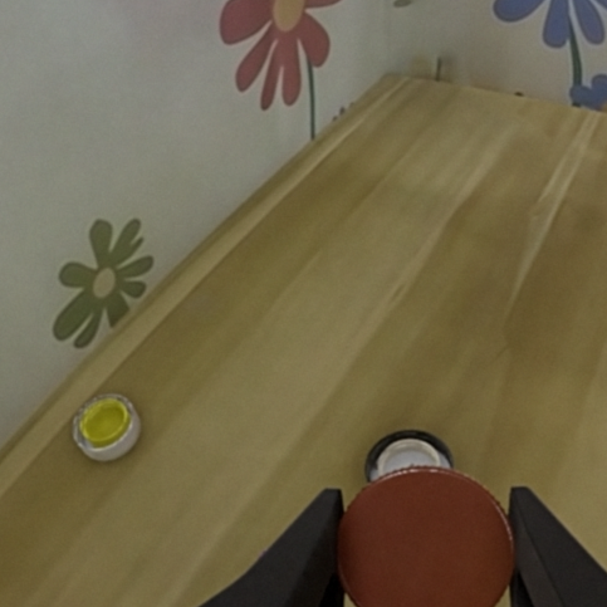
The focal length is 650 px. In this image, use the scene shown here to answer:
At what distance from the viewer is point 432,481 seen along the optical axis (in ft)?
0.328

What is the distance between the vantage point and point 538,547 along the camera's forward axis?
77mm

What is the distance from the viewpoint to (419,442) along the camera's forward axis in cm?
31.4

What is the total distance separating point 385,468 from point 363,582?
0.226 metres

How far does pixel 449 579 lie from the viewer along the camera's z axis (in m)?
0.095

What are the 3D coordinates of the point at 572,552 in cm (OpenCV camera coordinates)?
(3.3, 3.3, 7.4)

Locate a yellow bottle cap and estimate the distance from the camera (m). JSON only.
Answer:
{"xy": [106, 430], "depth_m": 0.368}

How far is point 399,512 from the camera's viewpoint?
10.0cm

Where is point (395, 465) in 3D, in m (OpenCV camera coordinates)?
(0.044, 0.082, 0.318)

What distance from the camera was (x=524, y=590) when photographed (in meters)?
0.091

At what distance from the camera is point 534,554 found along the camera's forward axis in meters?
0.077

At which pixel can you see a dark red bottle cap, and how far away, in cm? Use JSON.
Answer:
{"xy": [396, 539], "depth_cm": 9.9}

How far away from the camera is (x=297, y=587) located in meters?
0.073
